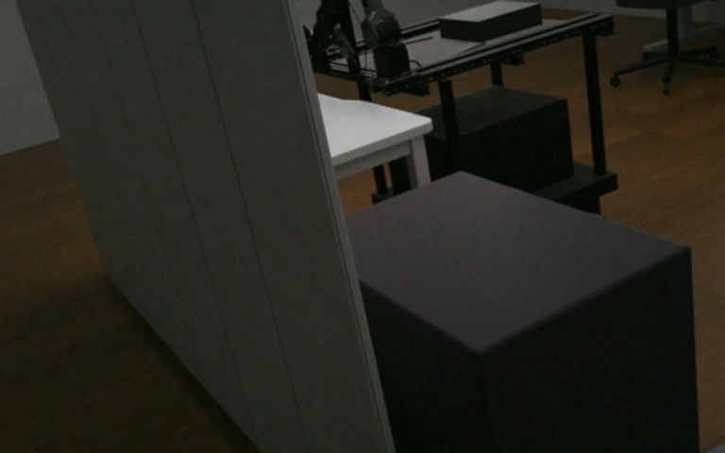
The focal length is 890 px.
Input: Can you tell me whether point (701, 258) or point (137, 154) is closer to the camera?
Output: It looks like point (137, 154) is nearer.
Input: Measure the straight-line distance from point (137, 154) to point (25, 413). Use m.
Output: Straight line: 0.95 m.
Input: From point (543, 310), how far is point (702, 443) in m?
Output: Somewhere around 0.81 m.
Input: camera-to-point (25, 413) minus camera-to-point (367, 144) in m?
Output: That's about 0.59 m.
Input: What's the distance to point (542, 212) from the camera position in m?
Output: I'd say 1.89 m.
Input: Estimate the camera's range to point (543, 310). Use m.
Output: The camera is 1.51 m from point (543, 310).
